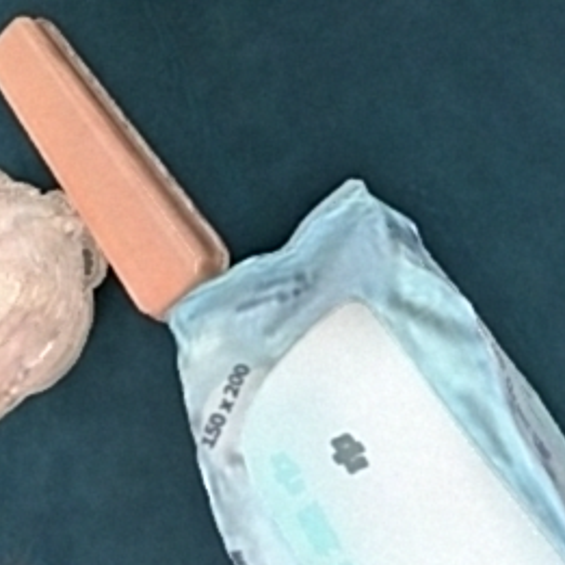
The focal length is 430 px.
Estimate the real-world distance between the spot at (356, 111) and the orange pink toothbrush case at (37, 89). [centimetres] 16.7cm
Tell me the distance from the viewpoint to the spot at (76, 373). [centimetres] 23.2cm
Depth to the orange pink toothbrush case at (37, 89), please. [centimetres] 19.2cm
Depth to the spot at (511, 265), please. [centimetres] 19.2cm
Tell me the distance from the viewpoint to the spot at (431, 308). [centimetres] 15.2cm
